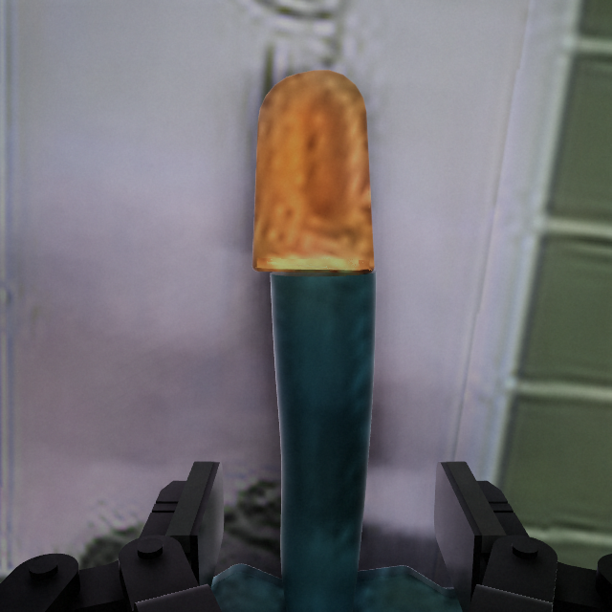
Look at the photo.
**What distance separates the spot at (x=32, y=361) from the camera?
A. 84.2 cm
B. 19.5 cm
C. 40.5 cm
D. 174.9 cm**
B

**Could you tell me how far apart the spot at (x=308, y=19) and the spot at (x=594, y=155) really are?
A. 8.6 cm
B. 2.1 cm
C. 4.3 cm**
A

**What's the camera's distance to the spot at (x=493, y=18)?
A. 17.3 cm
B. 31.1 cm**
A

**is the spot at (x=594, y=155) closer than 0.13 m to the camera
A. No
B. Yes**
A

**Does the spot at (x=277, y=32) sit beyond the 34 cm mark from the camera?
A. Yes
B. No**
B

